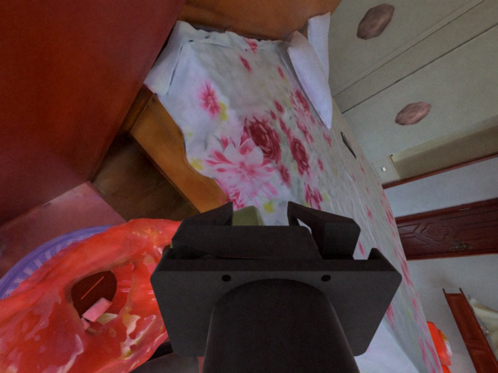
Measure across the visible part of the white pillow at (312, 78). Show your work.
Real size ≈ 49.4 cm
Opposite edges: (293, 34), (331, 121)
Apparent size = √((331 − 293)² + (121 − 34)²) = 95 px
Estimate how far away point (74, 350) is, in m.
0.308
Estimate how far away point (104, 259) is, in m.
0.327
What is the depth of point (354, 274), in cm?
7.3
